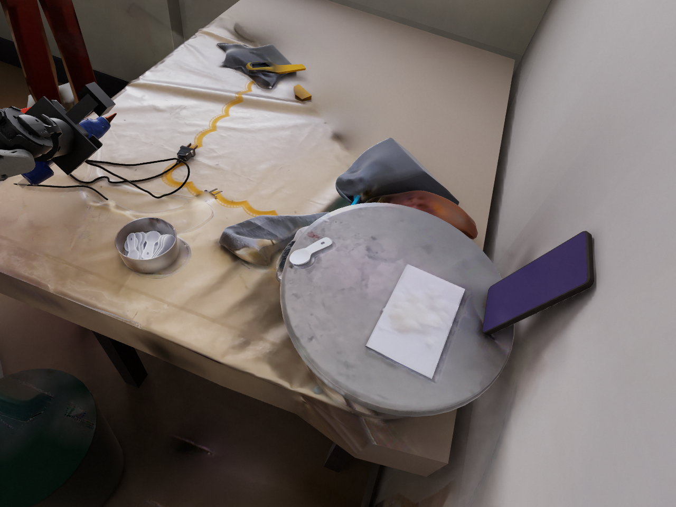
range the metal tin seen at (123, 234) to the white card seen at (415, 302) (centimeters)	51.6
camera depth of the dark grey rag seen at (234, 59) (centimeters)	115.1
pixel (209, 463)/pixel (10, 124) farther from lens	pixel (209, 463)
